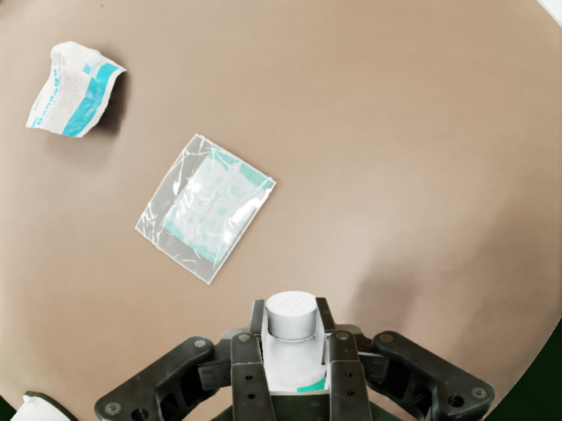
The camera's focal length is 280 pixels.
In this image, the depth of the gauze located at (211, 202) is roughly 23.2 cm.
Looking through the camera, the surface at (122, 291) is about 26.0 cm away.
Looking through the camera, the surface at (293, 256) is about 24.7 cm away.
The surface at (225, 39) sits 21.6 cm from the camera.
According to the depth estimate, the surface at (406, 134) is 22.6 cm from the camera.
